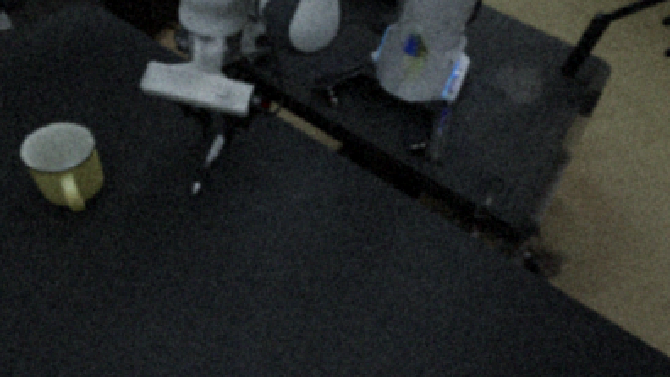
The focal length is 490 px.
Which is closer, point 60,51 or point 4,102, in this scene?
point 4,102

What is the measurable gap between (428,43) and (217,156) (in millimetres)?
402

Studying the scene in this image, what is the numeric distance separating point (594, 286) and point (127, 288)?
5.101ft

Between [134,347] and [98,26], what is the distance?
0.68m

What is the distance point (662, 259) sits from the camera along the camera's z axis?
1791 millimetres

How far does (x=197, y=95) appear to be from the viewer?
61.1 cm

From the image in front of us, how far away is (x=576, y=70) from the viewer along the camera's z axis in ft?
3.54

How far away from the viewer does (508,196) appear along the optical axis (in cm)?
85.0

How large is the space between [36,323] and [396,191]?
546mm

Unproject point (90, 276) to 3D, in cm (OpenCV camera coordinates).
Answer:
(-32.6, 11.7, 64.6)

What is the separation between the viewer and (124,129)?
812mm

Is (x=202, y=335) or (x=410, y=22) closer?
(x=202, y=335)

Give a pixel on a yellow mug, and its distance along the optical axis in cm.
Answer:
(65, 171), 64.1 cm

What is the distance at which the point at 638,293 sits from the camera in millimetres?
1682

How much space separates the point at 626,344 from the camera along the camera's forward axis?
71.1cm

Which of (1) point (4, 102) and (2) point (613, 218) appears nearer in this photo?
(1) point (4, 102)

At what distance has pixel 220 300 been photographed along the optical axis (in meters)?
0.66

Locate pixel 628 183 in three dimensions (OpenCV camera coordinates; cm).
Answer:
(119.9, -2.2, 201.4)
